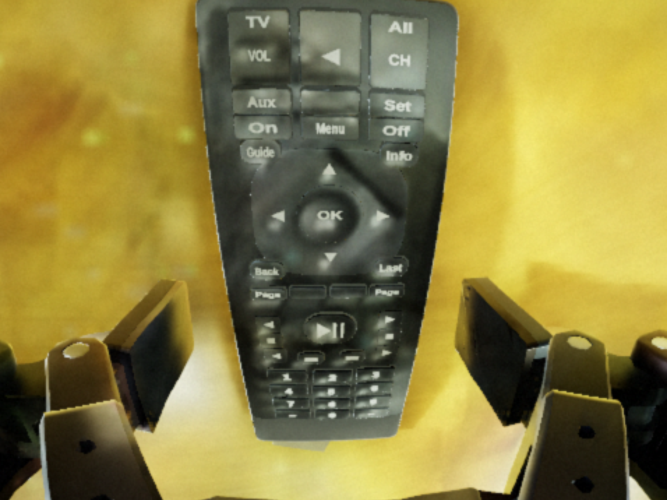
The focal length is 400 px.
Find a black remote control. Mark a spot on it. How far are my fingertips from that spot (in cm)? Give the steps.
Where the fingertips would meet: pixel (323, 303), depth ≈ 11.4 cm
Black remote control: pixel (317, 309), depth ≈ 11.0 cm
Forward = object depth - fingertip depth = 11.0 - 11.4 = -0.4 cm
Right of the fingertips ≈ -0.2 cm
Down from the fingertips ≈ 0.1 cm
Straight-line distance = sqrt(forward^2 + right^2 + down^2) = sqrt((-0.4)^2 + (-0.2)^2 + 0.1^2) = 0.5 cm
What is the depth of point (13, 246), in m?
0.099
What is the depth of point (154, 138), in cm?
11.2
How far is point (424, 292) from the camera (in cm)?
10.9
